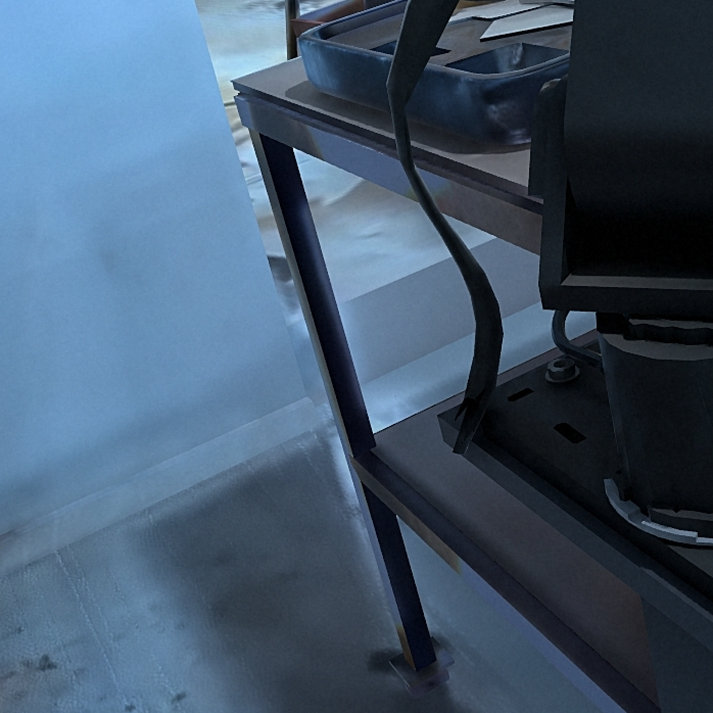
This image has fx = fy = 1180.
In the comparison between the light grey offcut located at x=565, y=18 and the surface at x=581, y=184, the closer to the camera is the surface at x=581, y=184.
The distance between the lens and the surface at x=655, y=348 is 12.5 inches.
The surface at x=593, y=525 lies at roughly 14.4 inches from the camera.
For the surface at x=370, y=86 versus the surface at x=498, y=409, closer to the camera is the surface at x=498, y=409.
